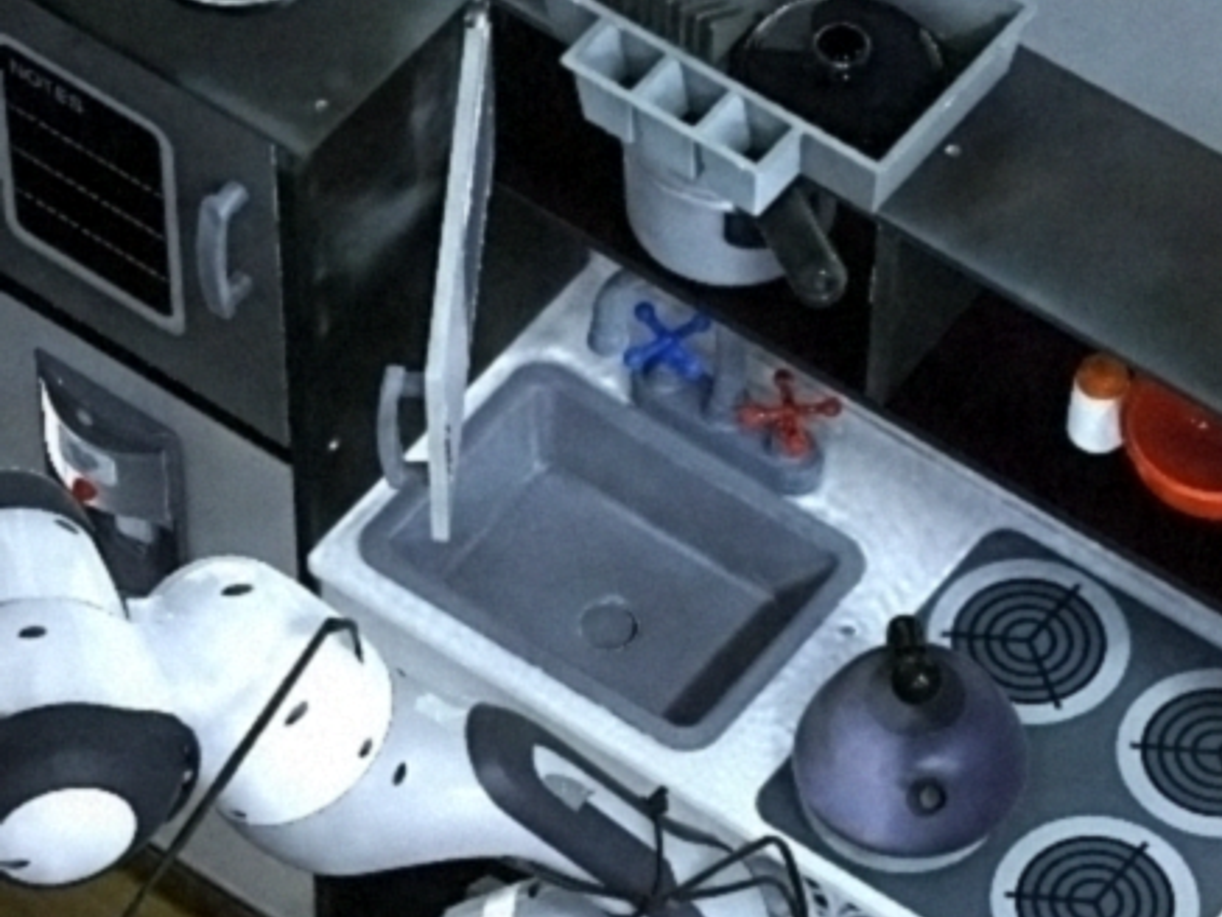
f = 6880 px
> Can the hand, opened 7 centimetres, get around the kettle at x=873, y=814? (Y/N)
N.
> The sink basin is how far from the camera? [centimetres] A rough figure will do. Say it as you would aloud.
Four hundred nine centimetres.
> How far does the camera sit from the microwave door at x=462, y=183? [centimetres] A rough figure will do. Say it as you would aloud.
Three hundred seventy-two centimetres.
